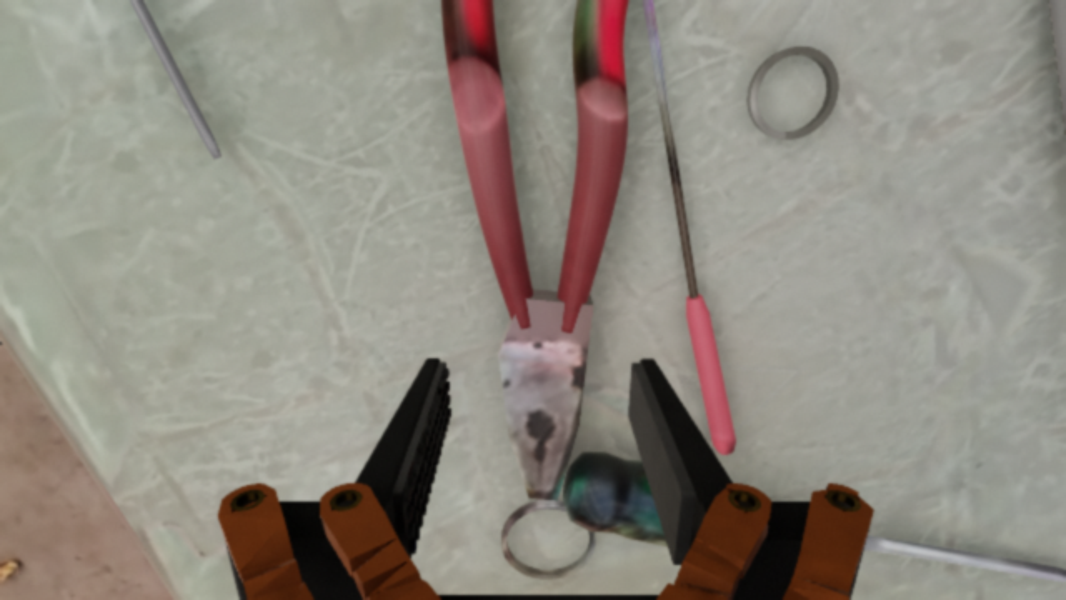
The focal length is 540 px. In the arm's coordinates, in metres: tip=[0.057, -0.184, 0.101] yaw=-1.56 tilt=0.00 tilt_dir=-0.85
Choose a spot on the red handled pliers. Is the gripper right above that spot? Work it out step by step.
Red handled pliers: pixel (545, 330)
Where the gripper would land: (539, 347)
Offset right in the picture ~ 0.003 m
Offset up in the picture ~ 0.008 m
Picture right, in the arm's axes = (cos(yaw), sin(yaw)) = (cos(-1.56), sin(-1.56)) = (0.011, -1.000)
Picture up, in the arm's axes = (-sin(yaw), cos(yaw)) = (1.000, 0.011)
Move = offset right * picture right + offset up * picture up = 0.003 * (0.011, -1.000) + 0.008 * (1.000, 0.011) = (0.008, -0.003) m
Target = tip + move = (0.057, -0.184) + (0.008, -0.003) = (0.065, -0.187) m
Length of the move = sqrt(0.008**2 + (-0.003)**2) = 0.009 m
Lined up (within 0.02 m)? 0.009 < 0.02, so yes
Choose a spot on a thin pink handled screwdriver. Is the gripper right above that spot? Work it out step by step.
Thin pink handled screwdriver: pixel (700, 317)
Where the gripper would land: (539, 347)
Offset right in the picture ~ 0.062 m
Offset up in the picture ~ 0.011 m
Picture right, in the arm's axes = (cos(yaw), sin(yaw)) = (cos(-1.56), sin(-1.56)) = (0.011, -1.000)
Picture up, in the arm's axes = (-sin(yaw), cos(yaw)) = (1.000, 0.011)
Move = offset right * picture right + offset up * picture up = 0.062 * (0.011, -1.000) + 0.011 * (1.000, 0.011) = (0.012, -0.062) m
Target = tip + move = (0.057, -0.184) + (0.012, -0.062) = (0.069, -0.246) m
Length of the move = sqrt(0.012**2 + (-0.062)**2) = 0.063 m
Lined up (within 0.02 m)? 0.063 >= 0.02, so no
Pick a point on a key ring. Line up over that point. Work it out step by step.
Key ring: pixel (570, 570)
Where the gripper would land: (539, 347)
Offset right in the picture ~ 0.016 m
Offset up in the picture ~ -0.120 m
Picture right, in the arm's axes = (cos(yaw), sin(yaw)) = (cos(-1.56), sin(-1.56)) = (0.011, -1.000)
Picture up, in the arm's axes = (-sin(yaw), cos(yaw)) = (1.000, 0.011)
Move = offset right * picture right + offset up * picture up = 0.016 * (0.011, -1.000) + (-0.120) * (1.000, 0.011) = (-0.120, -0.017) m
Target = tip + move = (0.057, -0.184) + (-0.120, -0.017) = (-0.063, -0.201) m
Length of the move = sqrt((-0.120)**2 + (-0.017)**2) = 0.121 m
Lined up before moving (within 0.02 m)? 0.121 >= 0.02, so no
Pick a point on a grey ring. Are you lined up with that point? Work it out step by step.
Grey ring: pixel (752, 104)
Where the gripper would land: (539, 347)
Offset right in the picture ~ 0.074 m
Offset up in the picture ~ 0.088 m
Picture right, in the arm's axes = (cos(yaw), sin(yaw)) = (cos(-1.56), sin(-1.56)) = (0.011, -1.000)
Picture up, in the arm's axes = (-sin(yaw), cos(yaw)) = (1.000, 0.011)
Move = offset right * picture right + offset up * picture up = 0.074 * (0.011, -1.000) + 0.088 * (1.000, 0.011) = (0.089, -0.073) m
Target = tip + move = (0.057, -0.184) + (0.089, -0.073) = (0.146, -0.257) m
Length of the move = sqrt(0.089**2 + (-0.073)**2) = 0.115 m
Lined up (within 0.02 m)? 0.115 >= 0.02, so no
